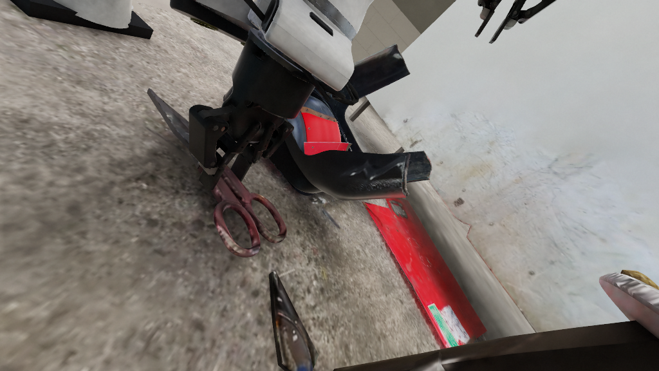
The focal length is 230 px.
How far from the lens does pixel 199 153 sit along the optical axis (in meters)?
0.227

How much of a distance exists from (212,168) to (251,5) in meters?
0.160

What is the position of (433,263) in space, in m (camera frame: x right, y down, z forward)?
(0.329, 0.248, 0.737)

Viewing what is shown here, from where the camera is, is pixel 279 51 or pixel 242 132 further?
pixel 242 132

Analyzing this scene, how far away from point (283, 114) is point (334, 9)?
97mm

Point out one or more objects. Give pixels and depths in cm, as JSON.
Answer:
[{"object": "maroon handled tin snips", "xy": [224, 189], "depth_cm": 28.4}, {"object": "long red metal sheet", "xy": [428, 290], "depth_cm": 57.1}]

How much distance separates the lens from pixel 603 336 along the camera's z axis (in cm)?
14.0

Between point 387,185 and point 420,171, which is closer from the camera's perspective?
point 387,185

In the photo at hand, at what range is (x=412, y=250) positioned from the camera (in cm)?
67.7

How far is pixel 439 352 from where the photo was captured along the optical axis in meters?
0.198

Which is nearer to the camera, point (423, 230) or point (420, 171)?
point (420, 171)

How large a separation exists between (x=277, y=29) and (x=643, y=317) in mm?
245

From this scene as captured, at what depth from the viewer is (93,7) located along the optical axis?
13.16 inches

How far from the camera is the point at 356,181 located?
32.5 cm

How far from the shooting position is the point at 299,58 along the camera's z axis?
0.506ft

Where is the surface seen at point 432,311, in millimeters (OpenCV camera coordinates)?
(222, 273, 504)

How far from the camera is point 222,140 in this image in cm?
25.0

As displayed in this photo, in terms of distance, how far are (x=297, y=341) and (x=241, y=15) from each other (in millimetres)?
328
